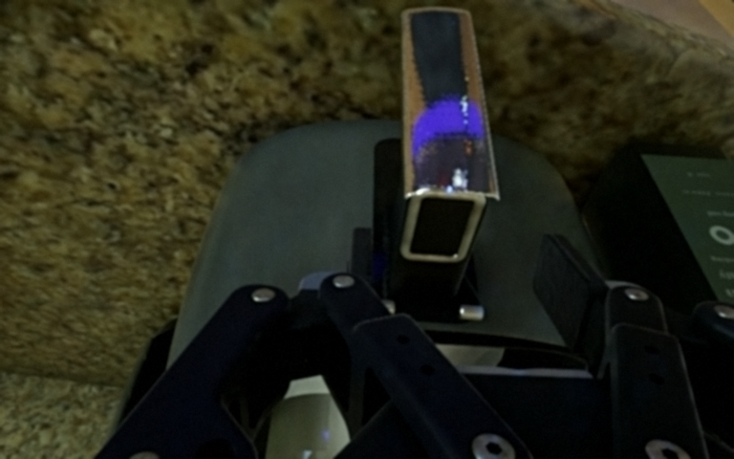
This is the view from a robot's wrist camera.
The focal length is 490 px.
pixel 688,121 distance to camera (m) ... 0.31
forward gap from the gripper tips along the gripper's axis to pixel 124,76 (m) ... 0.15
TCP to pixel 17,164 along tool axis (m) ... 0.18
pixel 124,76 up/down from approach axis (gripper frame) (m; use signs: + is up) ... +0.04
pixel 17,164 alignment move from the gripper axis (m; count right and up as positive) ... [-0.27, -0.02]
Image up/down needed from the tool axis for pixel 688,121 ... up
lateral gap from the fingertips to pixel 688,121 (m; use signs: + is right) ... +0.17
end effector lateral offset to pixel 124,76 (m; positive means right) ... -0.17
